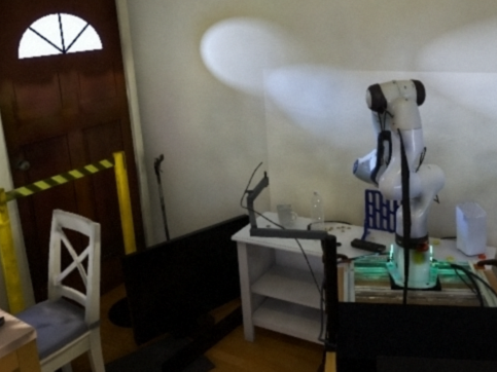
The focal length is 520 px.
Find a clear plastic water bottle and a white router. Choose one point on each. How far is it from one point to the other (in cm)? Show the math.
Clear plastic water bottle: pixel (317, 212), depth ≈ 268.7 cm
White router: pixel (470, 234), depth ≈ 228.4 cm
Gap in the image plane ≈ 63.3 cm
Depth gap = 268.7 - 228.4 = 40.3 cm
Total distance = √(gap in the image plane² + depth gap²) = √(63.3² + 40.3²) = 75.0 cm
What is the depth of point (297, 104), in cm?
281.9
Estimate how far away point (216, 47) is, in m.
3.02
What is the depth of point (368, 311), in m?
1.65
